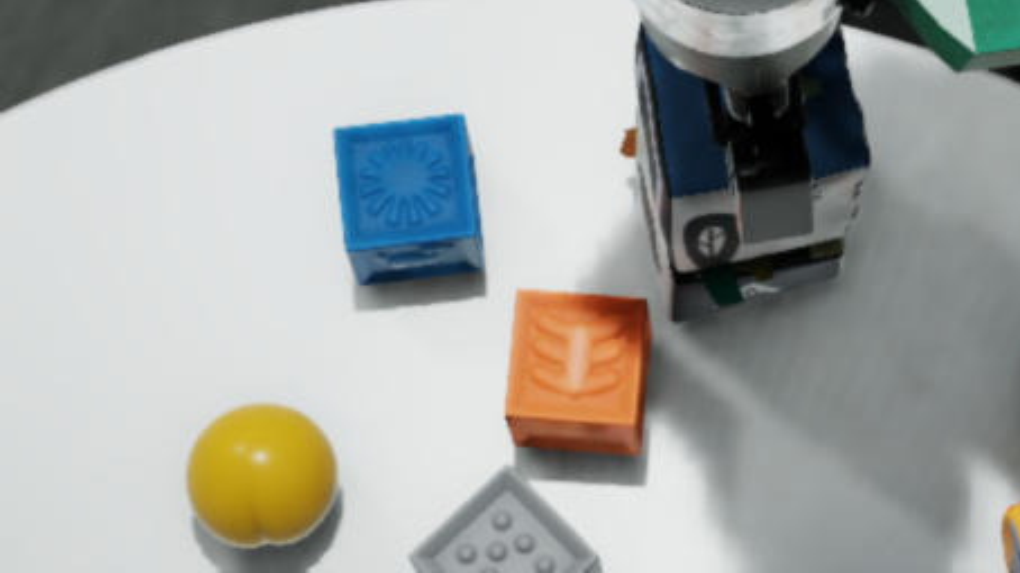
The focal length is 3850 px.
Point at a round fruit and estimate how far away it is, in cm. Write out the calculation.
Location: (234, 468)
Endpoints: (184, 483), (336, 464)
Size in pixels = sqrt((336 - 184)^2 + (483 - 464)^2) = 153 px
True size ≈ 6.1 cm
Distance from the camera = focal length * true size / size in pixels = 3850 * 6.1 / 153 = 153.5 cm
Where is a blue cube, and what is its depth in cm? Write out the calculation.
Location: (432, 221)
Endpoints: (341, 207), (478, 192)
Size in pixels = sqrt((478 - 341)^2 + (207 - 192)^2) = 138 px
True size ≈ 5.6 cm
Distance from the camera = focal length * true size / size in pixels = 3850 * 5.6 / 138 = 156.2 cm
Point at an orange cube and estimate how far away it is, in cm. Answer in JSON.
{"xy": [562, 394], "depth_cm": 155.7}
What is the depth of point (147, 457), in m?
1.60
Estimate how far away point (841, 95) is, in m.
1.48
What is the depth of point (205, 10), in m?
2.45
